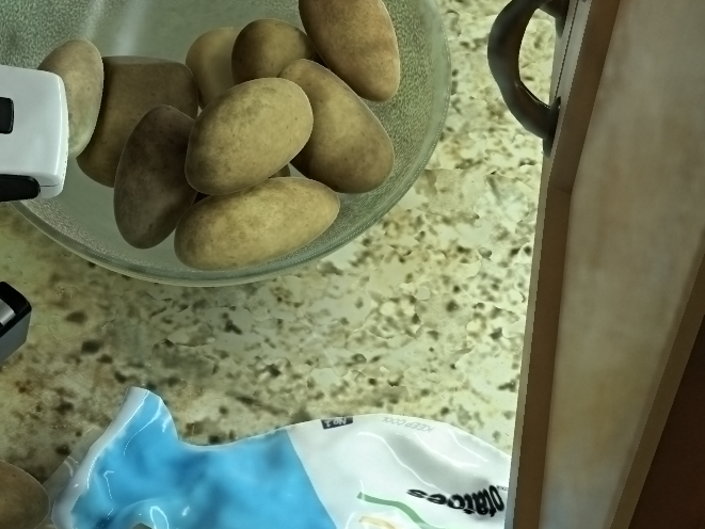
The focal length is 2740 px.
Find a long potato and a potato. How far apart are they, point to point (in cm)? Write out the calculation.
Long potato: at (330, 23), depth ≈ 161.9 cm
Potato: at (221, 158), depth ≈ 154.8 cm
Offset across the image ≈ 10.7 cm
Depth offset = 161.9 − 154.8 = 7.1 cm
Straight-line distance = √(offset across the image² + depth offset²) = √(10.7² + 7.1²) = 12.8 cm
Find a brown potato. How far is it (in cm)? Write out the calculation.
Position in the image: (250, 213)
Edge pixels: (173, 248), (339, 199)
Size in pixels = √((339 − 173)² + (248 − 199)²) = 173 px
True size ≈ 10.2 cm
Depth = focal length × true size / size in pixels = 2740 × 10.2 / 173 = 161.5 cm
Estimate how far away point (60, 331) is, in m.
1.622
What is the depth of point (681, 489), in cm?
60.0
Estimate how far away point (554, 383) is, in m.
0.962
